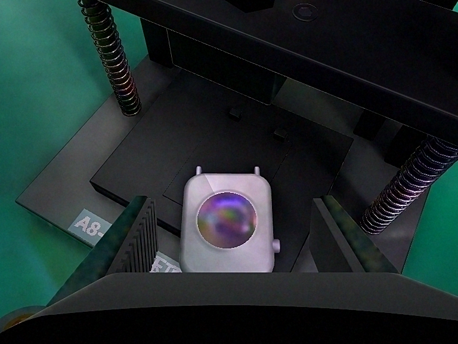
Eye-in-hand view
How far away from the viewer does the surface at [3, 218] sit? Tell me briefly. Around 19.6cm.
how much do we translate the arm in the plane perpendicular to the gripper's axis to target the surface at [3, 218]
Tell me briefly. Just 12.0cm to the left and 2.3cm down.
gripper has to go right for the surface at [87, 180]? Answer yes or no. No.
How far to the left or right of where the gripper is pointing is the surface at [85, 205]? Tell me briefly. Close to 7.0cm to the left.
How far should the end effector advance along its axis to be level with the surface at [87, 180]? Tell me briefly. The surface at [87, 180] is 4.5cm ahead.
